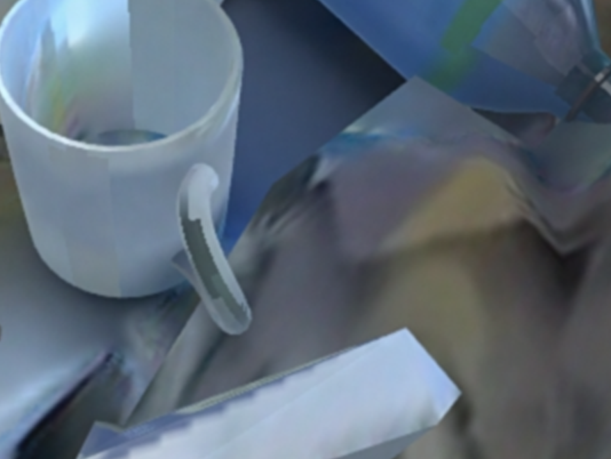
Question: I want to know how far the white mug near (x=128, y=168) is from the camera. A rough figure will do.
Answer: 30 cm

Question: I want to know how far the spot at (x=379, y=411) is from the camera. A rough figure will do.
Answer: 22 cm

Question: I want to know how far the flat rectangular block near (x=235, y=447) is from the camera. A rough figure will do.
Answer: 21 cm

